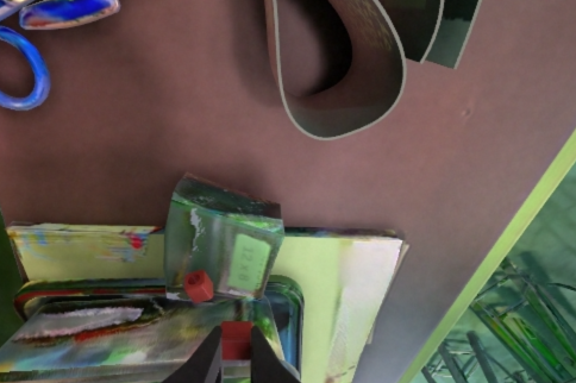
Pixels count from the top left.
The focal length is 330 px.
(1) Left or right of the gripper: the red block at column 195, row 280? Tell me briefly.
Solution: left
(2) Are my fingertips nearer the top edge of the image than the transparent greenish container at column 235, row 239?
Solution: No.
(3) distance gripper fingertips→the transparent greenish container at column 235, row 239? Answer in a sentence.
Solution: The gap is 48 mm.
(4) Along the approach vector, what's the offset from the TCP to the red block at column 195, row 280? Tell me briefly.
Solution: Something like 42 mm.
